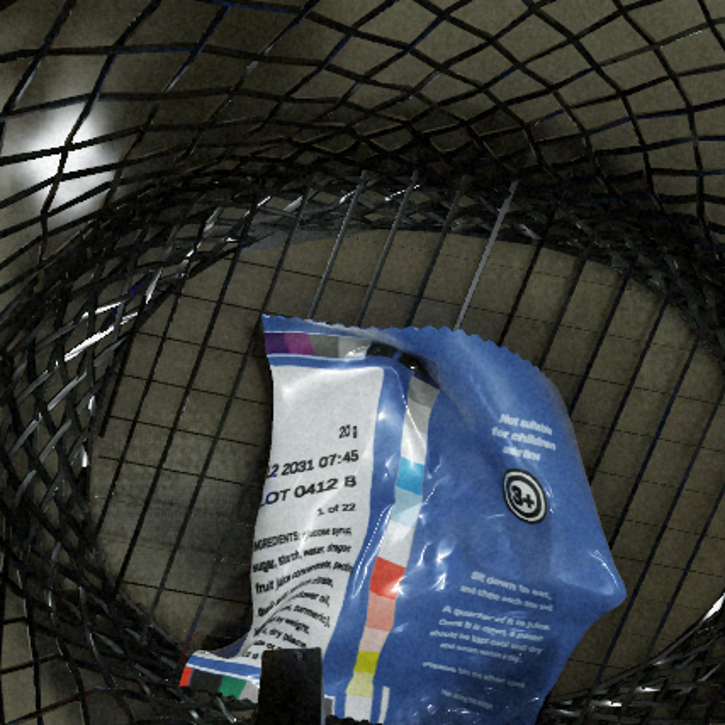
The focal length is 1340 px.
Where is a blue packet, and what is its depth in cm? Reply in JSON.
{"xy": [384, 438], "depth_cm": 23.9}
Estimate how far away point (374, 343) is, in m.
0.24
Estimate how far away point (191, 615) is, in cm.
25.6
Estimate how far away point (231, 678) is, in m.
0.25
